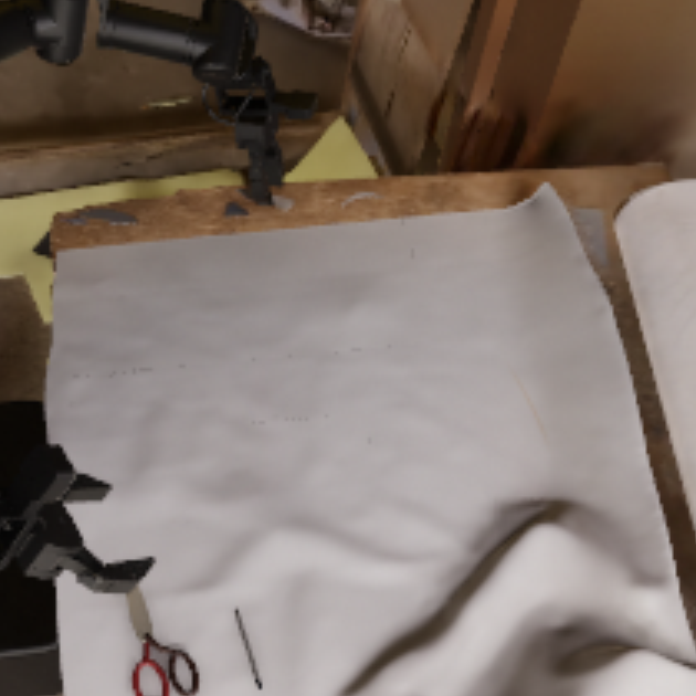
Q1. How far is the spot at (193, 233) away from the wrinkled grey sheet at (425, 432)? Measure in meters.
A1. It comes to 0.58 metres.

Q2. For this image, determine the depth of the wrinkled grey sheet at (425, 432). Measure in meters.
A2. Around 1.81 metres.

Q3. What's nearer the camera in this picture, the spot at (193, 233) or the spot at (104, 18)?
A3. The nearer one is the spot at (104, 18).

Q4. Need to know if the spot at (439, 200) is further from the camera than the spot at (634, 608). (Y/N)
A4. Y

Q5. Tell me if the spot at (309, 164) is farther away than the spot at (548, 160). (Y/N)
A5. Y

Q6. What's the depth to the spot at (101, 246)? Measure in meters.
A6. That's 1.97 metres.

